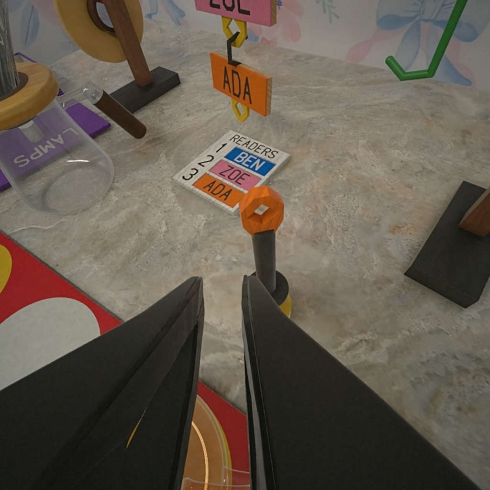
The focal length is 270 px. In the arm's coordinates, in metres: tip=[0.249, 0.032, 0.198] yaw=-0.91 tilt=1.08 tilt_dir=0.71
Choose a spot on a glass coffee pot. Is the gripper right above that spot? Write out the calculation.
Glass coffee pot: pixel (46, 174)
Going straight down, the gripper lands at: (252, 365)
Offset right in the picture ≈ -0.199 m
Offset up in the picture ≈ 0.171 m
Picture right, in the arm's axes = (cos(yaw), sin(yaw)) = (cos(-0.91), sin(-0.91)) = (0.614, -0.790)
Picture up, in the arm's axes = (-sin(yaw), cos(yaw)) = (0.790, 0.614)
Move = offset right × picture right + offset up × picture up = -0.199 × (0.614, -0.790) + 0.171 × (0.790, 0.614) = (0.013, 0.262) m
Goal = tip + move = (0.249, 0.032) + (0.013, 0.262) = (0.262, 0.294) m
Distance to move = √(0.013² + 0.262²) = 0.262 m
Lined up (within 0.02 m)? 0.262 ≥ 0.02, so no
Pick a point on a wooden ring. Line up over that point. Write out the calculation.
Wooden ring: pixel (29, 98)
Going straight down, the gripper lands at: (252, 365)
Offset right in the picture ≈ -0.173 m
Offset up in the picture ≈ 0.189 m
Picture right, in the arm's axes = (cos(yaw), sin(yaw)) = (cos(-0.91), sin(-0.91)) = (0.614, -0.790)
Picture up, in the arm's axes = (-sin(yaw), cos(yaw)) = (0.790, 0.614)
Move = offset right × picture right + offset up × picture up = -0.173 × (0.614, -0.790) + 0.189 × (0.790, 0.614) = (0.043, 0.253) m
Goal = tip + move = (0.249, 0.032) + (0.043, 0.253) = (0.292, 0.285) m
Distance to move = √(0.043² + 0.253²) = 0.257 m
Lined up already (within 0.02 m)? 0.257 ≥ 0.02, so no
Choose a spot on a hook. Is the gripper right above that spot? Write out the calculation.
Hook: pixel (462, 3)
Going straight down, the gripper lands at: (252, 365)
Offset right in the picture ≈ 0.114 m
Offset up in the picture ≈ 0.130 m
Picture right, in the arm's axes = (cos(yaw), sin(yaw)) = (cos(-0.91), sin(-0.91)) = (0.614, -0.790)
Picture up, in the arm's axes = (-sin(yaw), cos(yaw)) = (0.790, 0.614)
Move = offset right × picture right + offset up × picture up = 0.114 × (0.614, -0.790) + 0.130 × (0.790, 0.614) = (0.173, -0.010) m
Goal = tip + move = (0.249, 0.032) + (0.173, -0.010) = (0.422, 0.022) m
Distance to move = √(0.173² + (-0.010)²) = 0.173 m
Lined up (within 0.02 m)? 0.173 ≥ 0.02, so no
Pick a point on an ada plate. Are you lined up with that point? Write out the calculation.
Ada plate: pixel (249, 94)
Going straight down, the gripper lands at: (252, 365)
Offset right in the picture ≈ 0.007 m
Offset up in the picture ≈ 0.226 m
Picture right, in the arm's axes = (cos(yaw), sin(yaw)) = (cos(-0.91), sin(-0.91)) = (0.614, -0.790)
Picture up, in the arm's axes = (-sin(yaw), cos(yaw)) = (0.790, 0.614)
Move = offset right × picture right + offset up × picture up = 0.007 × (0.614, -0.790) + 0.226 × (0.790, 0.614) = (0.183, 0.133) m
Goal = tip + move = (0.249, 0.032) + (0.183, 0.133) = (0.432, 0.165) m
Distance to move = √(0.183² + 0.133²) = 0.226 m
Lined up (within 0.02 m)? 0.226 ≥ 0.02, so no
